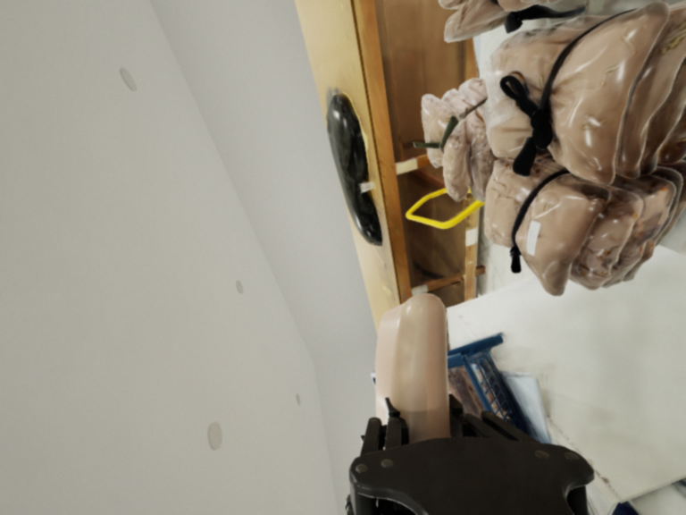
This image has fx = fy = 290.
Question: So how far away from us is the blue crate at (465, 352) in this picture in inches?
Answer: Close to 26.9 in.

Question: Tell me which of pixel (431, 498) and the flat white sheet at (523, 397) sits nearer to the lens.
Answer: Pixel (431, 498) is in front.

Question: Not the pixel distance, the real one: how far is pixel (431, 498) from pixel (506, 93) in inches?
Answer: I get 14.7 in.

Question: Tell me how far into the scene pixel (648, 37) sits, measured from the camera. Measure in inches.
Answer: 8.4 in from the camera.

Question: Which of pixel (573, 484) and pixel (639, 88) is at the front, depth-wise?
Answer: Closer: pixel (573, 484)

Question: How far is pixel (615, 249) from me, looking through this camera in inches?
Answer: I'd say 11.8 in.

